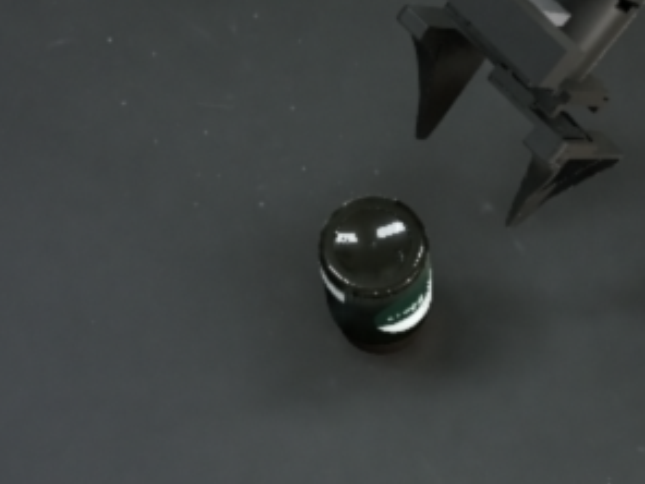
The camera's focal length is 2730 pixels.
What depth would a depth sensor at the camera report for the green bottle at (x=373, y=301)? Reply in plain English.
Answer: Relative to the camera, the green bottle at (x=373, y=301) sits at a depth of 5.2 ft.
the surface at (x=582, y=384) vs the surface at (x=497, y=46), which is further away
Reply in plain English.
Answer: Of the pair the surface at (x=582, y=384) and the surface at (x=497, y=46), the one farther out is the surface at (x=582, y=384).
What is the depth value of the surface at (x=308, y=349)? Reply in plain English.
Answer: The surface at (x=308, y=349) is at a depth of 5.5 ft.
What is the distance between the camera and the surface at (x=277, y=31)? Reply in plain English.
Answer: The camera's distance to the surface at (x=277, y=31) comes out to 5.8 ft.
